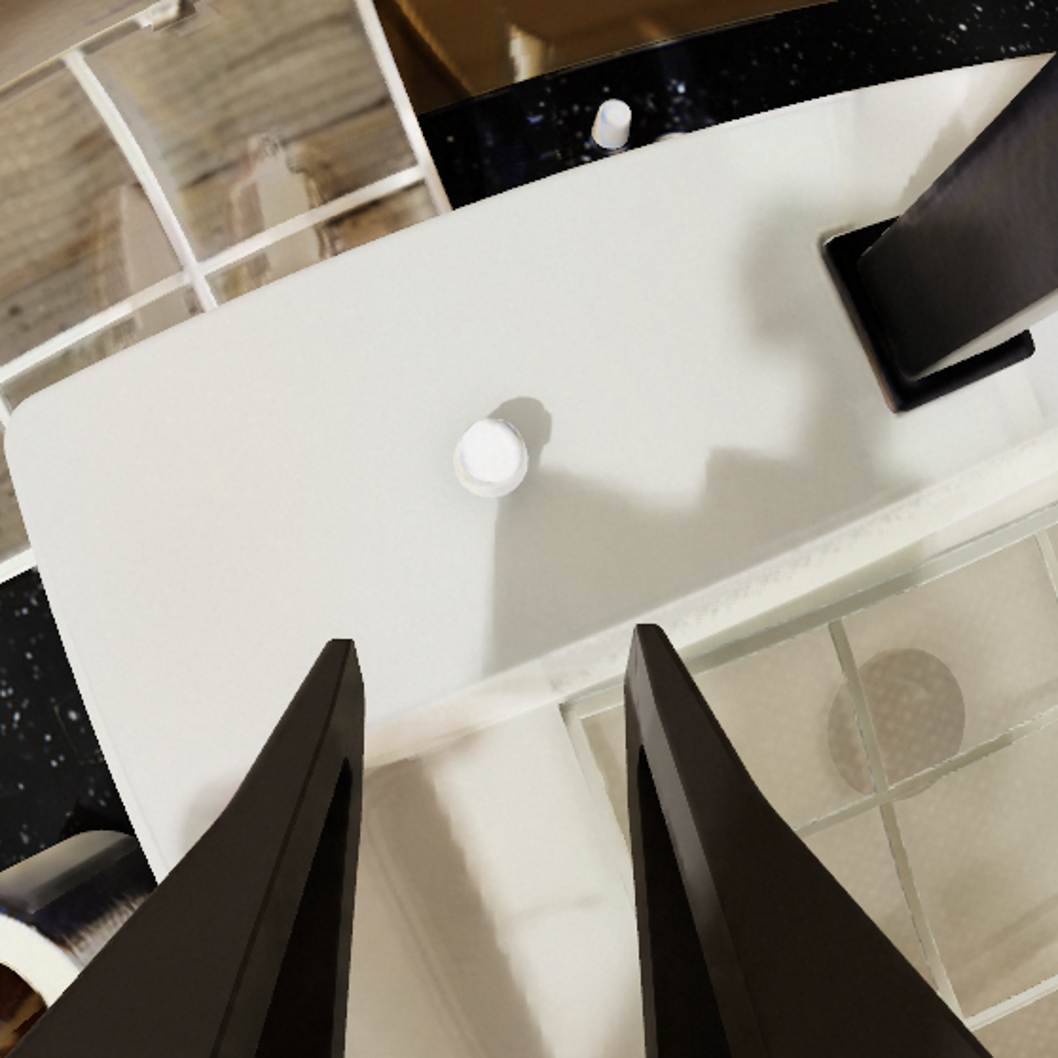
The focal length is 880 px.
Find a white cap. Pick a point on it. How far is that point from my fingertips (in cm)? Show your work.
Where the fingertips would meet: at (493, 657), depth ≈ 11.5 cm
White cap: at (497, 467), depth ≈ 16.2 cm
Ahead = object depth − fingertip depth = 16.2 − 11.5 = 4.7 cm
Right of the fingertips ≈ 0.0 cm
Down from the fingertips ≈ -2.7 cm
Total distance = √(ahead² + right² + down²) = √(4.7² + 0.0² + (-2.7)²) = 5.4 cm
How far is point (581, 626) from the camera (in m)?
0.18
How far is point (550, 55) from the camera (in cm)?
32.9
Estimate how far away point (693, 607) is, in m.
0.20
